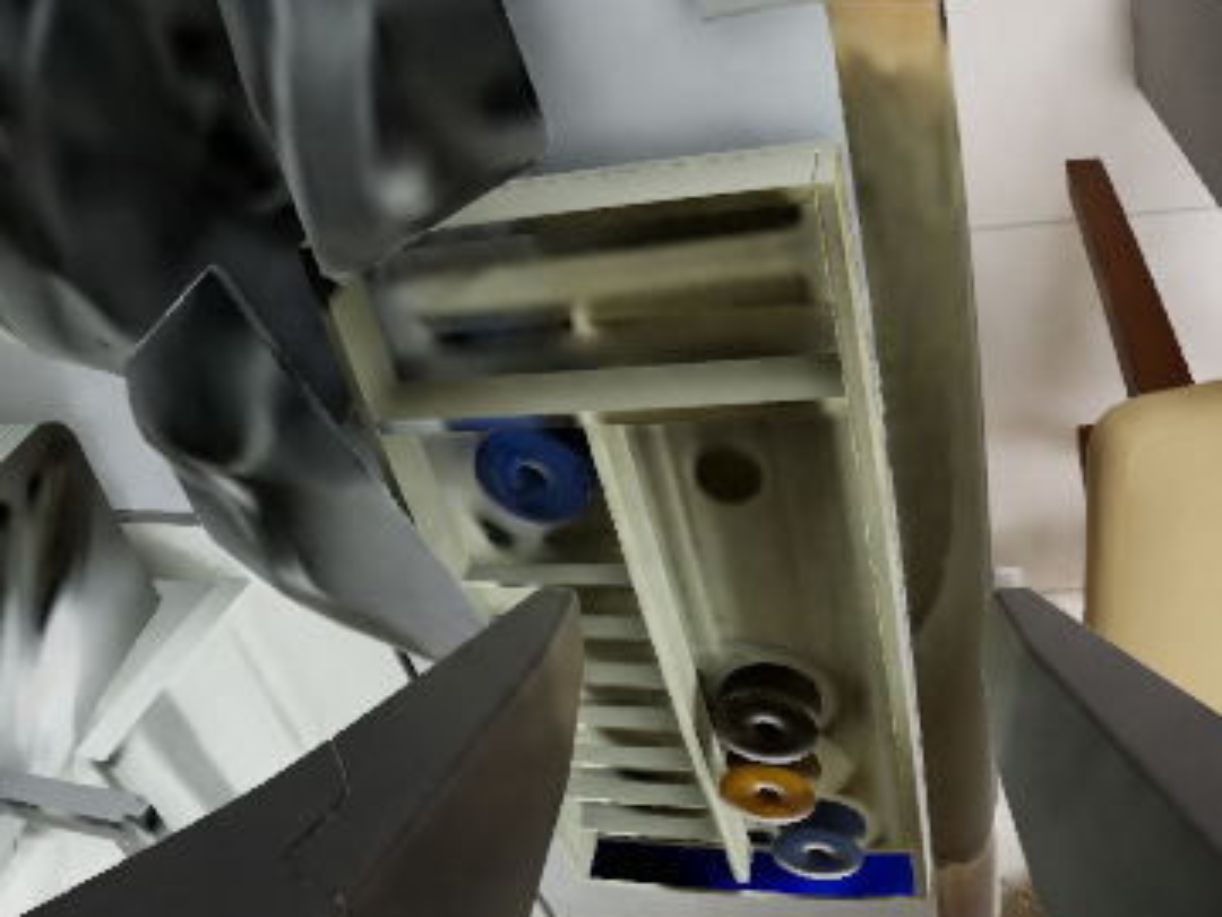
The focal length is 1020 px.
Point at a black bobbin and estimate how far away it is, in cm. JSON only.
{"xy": [755, 711], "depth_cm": 18.7}
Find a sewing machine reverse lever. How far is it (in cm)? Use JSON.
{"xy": [66, 806], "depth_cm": 13.4}
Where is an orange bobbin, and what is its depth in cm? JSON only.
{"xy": [755, 782], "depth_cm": 19.8}
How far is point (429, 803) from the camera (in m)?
0.060
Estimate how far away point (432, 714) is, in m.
0.072
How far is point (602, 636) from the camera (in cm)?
18.9
